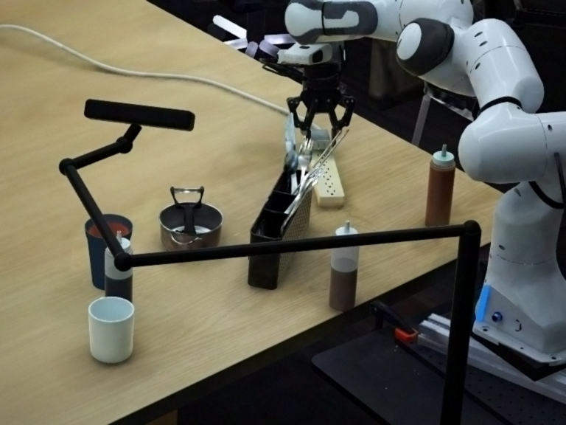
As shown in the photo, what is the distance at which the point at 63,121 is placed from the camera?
4119 mm

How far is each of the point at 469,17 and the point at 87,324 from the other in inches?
34.33

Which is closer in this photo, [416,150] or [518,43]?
[518,43]

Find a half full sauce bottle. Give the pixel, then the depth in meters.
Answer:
[341, 258], 3.489 meters

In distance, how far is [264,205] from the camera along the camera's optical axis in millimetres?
3636

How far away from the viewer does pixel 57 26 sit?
14.788 ft

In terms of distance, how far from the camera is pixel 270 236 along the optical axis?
3651 mm

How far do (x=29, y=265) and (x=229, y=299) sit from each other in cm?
38.0

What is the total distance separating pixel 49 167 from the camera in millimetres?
3952

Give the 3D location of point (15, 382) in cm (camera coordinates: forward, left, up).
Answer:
(331.9, 44.8, -28.5)

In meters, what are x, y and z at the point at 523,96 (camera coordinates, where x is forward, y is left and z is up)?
(3.292, -0.400, 0.193)

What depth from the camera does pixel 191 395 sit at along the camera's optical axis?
3349 millimetres

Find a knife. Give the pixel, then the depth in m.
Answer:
(289, 126), 3.783 m

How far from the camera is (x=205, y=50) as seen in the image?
14.540 ft

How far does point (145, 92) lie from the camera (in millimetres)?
4246

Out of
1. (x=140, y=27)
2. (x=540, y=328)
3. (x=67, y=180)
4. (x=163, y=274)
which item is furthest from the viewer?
(x=140, y=27)

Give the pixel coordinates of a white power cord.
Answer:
(117, 70)

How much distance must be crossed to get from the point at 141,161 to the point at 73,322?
1.935 feet

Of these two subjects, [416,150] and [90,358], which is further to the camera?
[416,150]

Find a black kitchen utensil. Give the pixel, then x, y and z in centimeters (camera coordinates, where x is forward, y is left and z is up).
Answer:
(189, 209), at (372.4, 17.7, 0.6)

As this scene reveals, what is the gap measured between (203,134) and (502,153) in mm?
1046

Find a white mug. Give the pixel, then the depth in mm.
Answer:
(115, 328), 3336 mm
